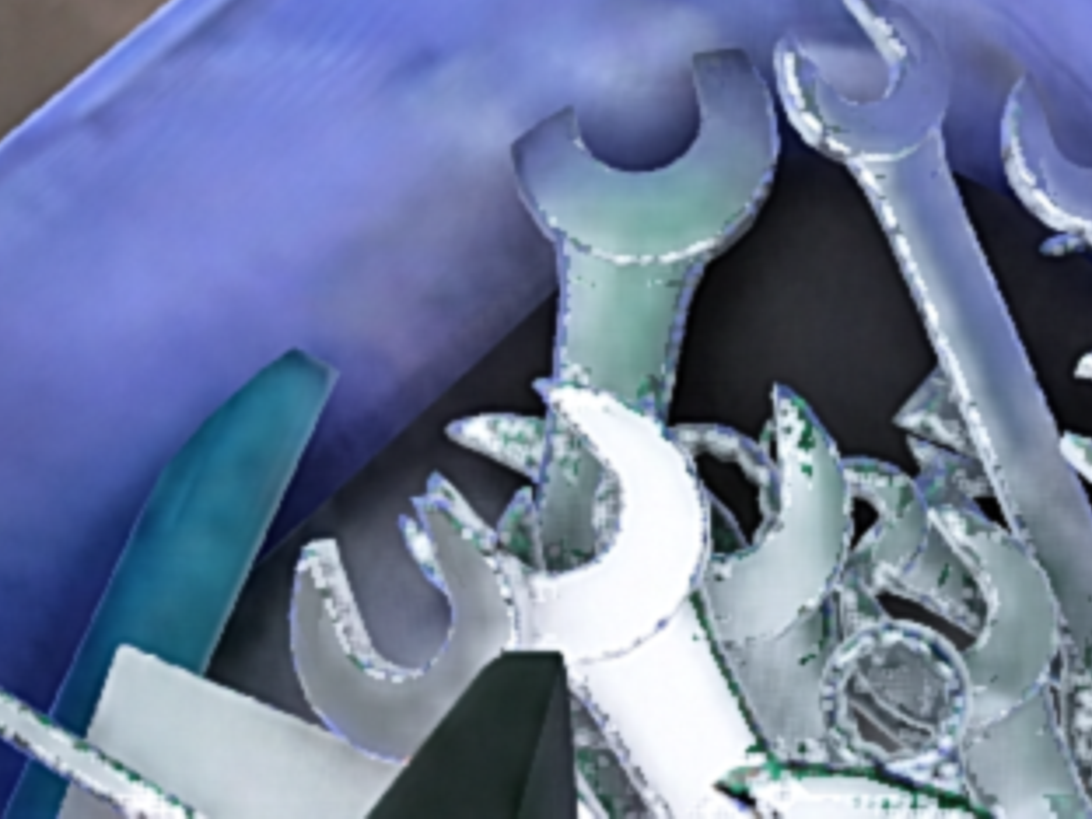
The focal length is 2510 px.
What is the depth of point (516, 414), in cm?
36.8
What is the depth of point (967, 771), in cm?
31.3
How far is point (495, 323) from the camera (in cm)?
38.1
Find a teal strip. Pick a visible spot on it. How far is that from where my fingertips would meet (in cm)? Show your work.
Where the fingertips would meet: at (837, 733), depth ≈ 11.2 cm
Teal strip: at (215, 547), depth ≈ 35.1 cm
Forward = object depth - fingertip depth = 35.1 - 11.2 = 23.9 cm
Right of the fingertips ≈ -9.4 cm
Down from the fingertips ≈ 3.2 cm
Straight-line distance = √(forward² + right² + down²) = √(23.9² + (-9.4)² + 3.2²) = 25.9 cm
